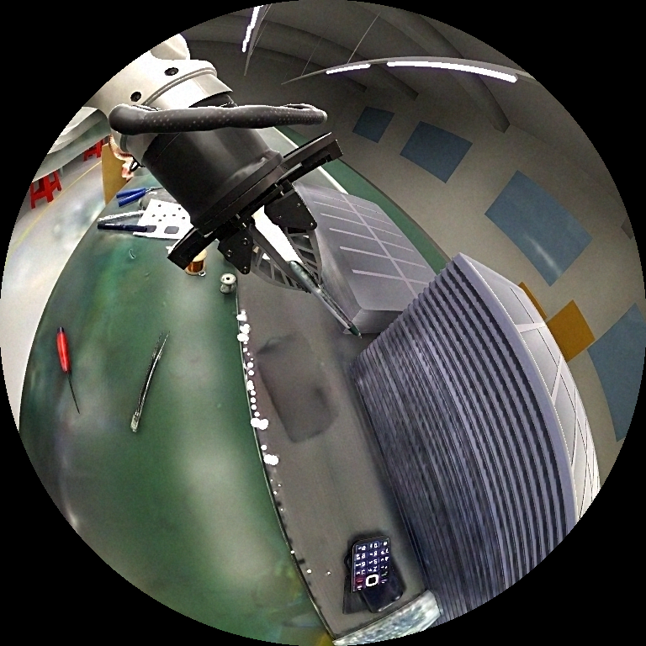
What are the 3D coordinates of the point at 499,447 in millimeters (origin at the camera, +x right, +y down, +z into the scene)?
(144, 101, 122)

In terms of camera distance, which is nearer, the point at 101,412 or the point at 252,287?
the point at 101,412

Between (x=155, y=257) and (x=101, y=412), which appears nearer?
(x=101, y=412)

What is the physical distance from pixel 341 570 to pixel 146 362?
35.2 cm

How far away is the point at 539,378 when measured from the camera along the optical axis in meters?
0.10

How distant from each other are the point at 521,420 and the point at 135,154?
1.031ft

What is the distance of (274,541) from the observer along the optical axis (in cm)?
16.2

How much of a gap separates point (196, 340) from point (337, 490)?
268mm

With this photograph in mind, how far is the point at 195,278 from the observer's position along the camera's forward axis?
13.25 inches

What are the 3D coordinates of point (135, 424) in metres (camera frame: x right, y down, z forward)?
(-0.215, 0.116, 0.172)

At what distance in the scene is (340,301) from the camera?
13.97 inches

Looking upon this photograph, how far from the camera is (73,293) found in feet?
0.68

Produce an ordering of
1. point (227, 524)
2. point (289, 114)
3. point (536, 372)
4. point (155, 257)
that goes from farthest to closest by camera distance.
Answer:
point (155, 257) → point (227, 524) → point (536, 372) → point (289, 114)

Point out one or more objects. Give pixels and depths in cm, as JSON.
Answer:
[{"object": "dark blue keypad phone", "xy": [364, 568], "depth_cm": 13.6}]

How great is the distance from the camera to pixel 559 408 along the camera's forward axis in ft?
0.34

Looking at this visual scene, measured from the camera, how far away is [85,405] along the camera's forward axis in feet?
0.49

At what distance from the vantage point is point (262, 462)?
215 millimetres

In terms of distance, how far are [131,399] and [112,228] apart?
39.3cm
